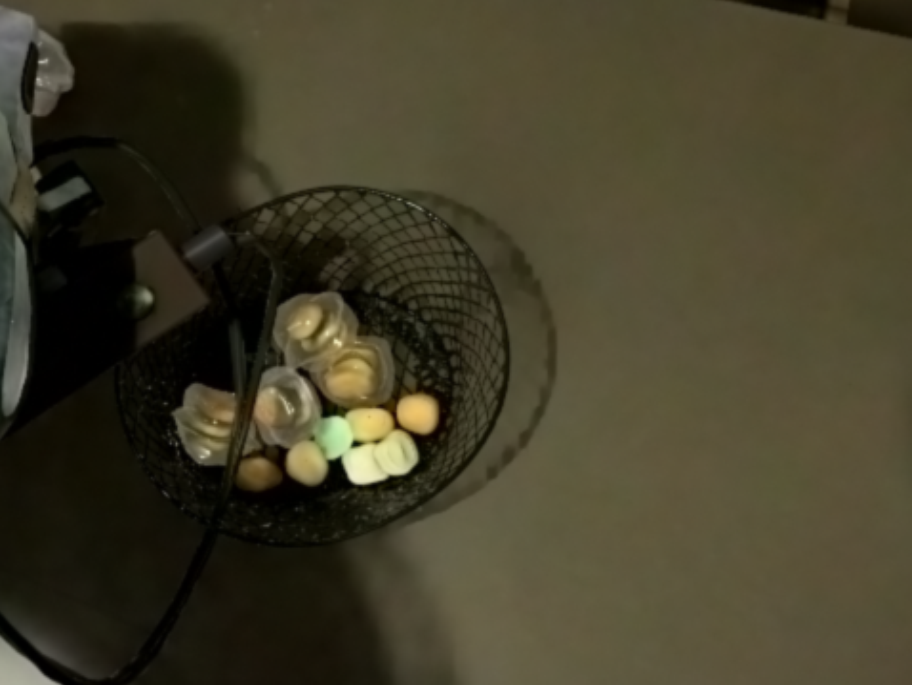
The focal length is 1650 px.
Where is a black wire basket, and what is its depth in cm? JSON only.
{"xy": [300, 491], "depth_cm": 92.4}
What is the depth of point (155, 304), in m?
0.73
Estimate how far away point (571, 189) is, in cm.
97.4
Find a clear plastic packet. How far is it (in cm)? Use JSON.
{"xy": [277, 392], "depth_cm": 89.6}
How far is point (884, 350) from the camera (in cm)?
99.3
